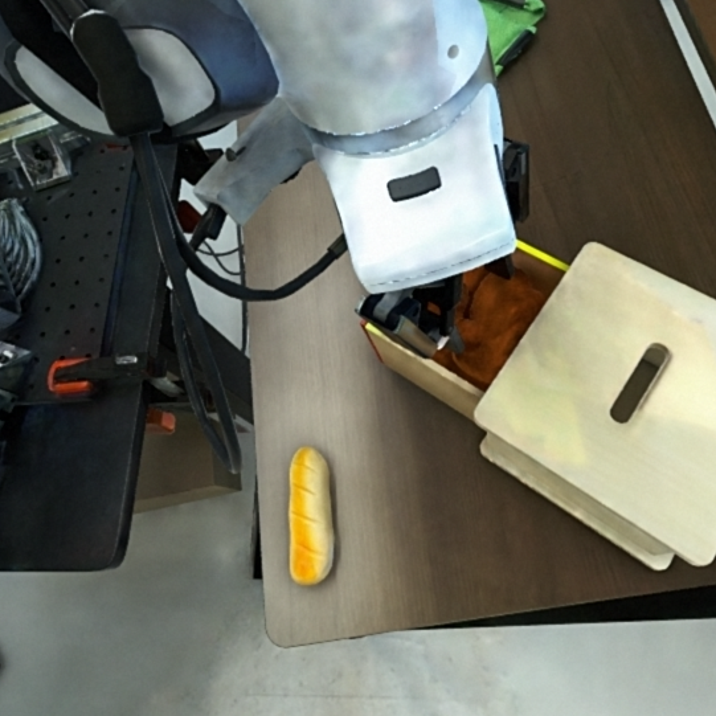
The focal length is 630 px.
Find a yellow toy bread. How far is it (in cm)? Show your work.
Location: (313, 481)
Edges: (309, 447), (313, 583)
Span in pixels = √((313 - 309)² + (583 - 447)²) = 136 px
Real span ≈ 9.8 cm
Distance = focal length · real span / span in pixels = 630 · 9.8 / 136 = 45.4 cm
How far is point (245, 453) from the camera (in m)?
1.272
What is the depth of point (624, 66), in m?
0.608
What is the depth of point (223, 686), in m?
1.112
